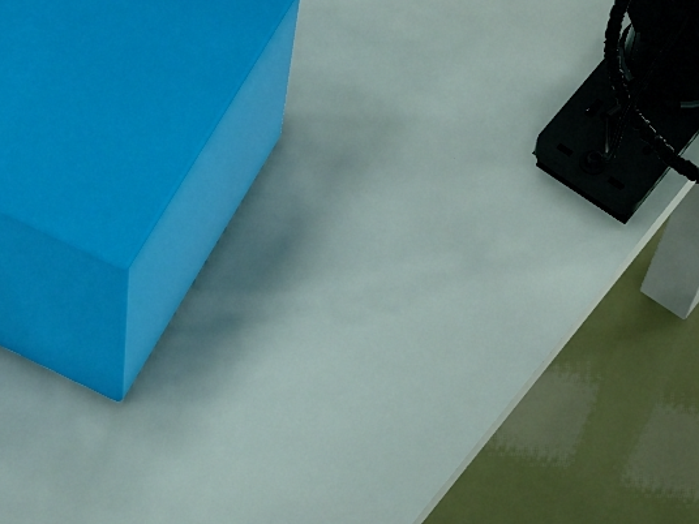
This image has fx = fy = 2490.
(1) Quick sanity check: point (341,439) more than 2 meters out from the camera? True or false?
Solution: False
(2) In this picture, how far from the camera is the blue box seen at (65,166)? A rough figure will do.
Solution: Approximately 1.2 meters
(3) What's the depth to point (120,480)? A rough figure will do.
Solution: Approximately 1.3 meters
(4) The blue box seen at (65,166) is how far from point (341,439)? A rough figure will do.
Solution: Approximately 0.2 meters
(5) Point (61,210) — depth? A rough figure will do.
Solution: Approximately 1.2 meters
